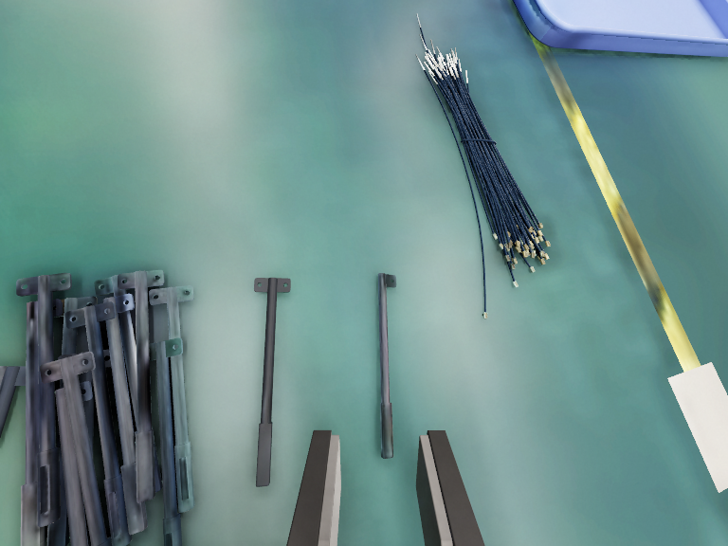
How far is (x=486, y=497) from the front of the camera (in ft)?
0.544

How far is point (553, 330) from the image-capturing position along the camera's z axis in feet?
0.686

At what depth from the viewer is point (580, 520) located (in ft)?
0.575

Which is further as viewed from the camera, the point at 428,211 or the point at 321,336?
the point at 428,211

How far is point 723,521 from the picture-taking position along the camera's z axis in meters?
0.199

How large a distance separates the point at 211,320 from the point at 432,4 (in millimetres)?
314

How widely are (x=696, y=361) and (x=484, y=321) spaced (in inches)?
6.81

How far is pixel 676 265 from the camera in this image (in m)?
0.261

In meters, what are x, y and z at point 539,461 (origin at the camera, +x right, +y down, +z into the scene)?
(0.097, 0.104, 0.179)

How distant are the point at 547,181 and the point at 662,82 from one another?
0.788 feet

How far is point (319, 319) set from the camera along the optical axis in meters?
0.171

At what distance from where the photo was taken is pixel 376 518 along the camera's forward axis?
0.491 ft

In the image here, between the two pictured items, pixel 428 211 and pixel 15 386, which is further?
pixel 428 211

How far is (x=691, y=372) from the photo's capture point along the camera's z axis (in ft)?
0.753

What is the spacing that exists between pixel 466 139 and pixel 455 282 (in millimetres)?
108

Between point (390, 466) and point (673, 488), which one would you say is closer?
point (390, 466)

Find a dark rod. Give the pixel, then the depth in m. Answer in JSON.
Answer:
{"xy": [263, 458], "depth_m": 0.141}

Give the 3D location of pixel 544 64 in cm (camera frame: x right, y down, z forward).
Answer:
(16.5, -19.1, 29.8)
